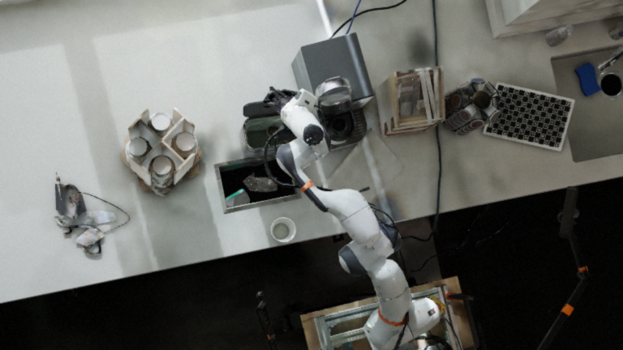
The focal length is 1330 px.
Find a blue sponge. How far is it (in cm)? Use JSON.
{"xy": [585, 78], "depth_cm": 513.2}
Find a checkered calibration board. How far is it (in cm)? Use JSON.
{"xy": [550, 119], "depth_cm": 490.3}
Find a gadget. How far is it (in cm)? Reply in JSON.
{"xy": [67, 198], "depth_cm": 466.9}
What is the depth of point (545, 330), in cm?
575.6
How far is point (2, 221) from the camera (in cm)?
469.3
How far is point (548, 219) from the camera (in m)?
5.800
